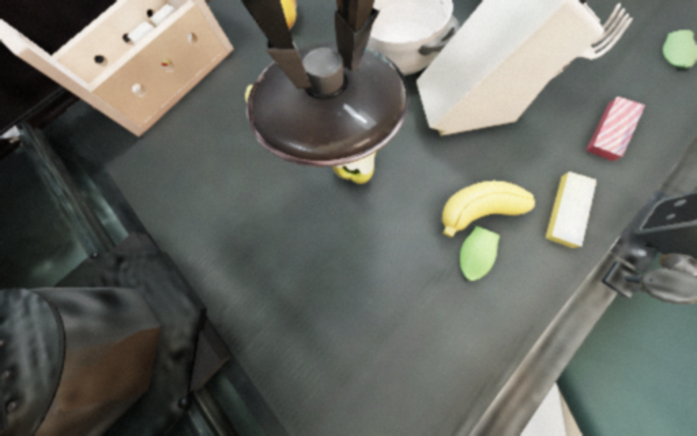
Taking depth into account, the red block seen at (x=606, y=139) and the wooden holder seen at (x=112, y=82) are 59.2 cm apart.
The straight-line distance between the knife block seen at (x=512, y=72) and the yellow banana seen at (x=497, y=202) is 11.9 cm.
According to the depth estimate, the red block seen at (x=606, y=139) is 25.8 cm from the camera.
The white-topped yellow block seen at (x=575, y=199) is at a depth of 24.3 cm.
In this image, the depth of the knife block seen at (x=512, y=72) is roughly 21.6 cm.
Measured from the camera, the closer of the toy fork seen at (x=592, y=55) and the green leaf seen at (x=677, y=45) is the toy fork.
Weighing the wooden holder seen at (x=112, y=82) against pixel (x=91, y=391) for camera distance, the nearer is pixel (x=91, y=391).
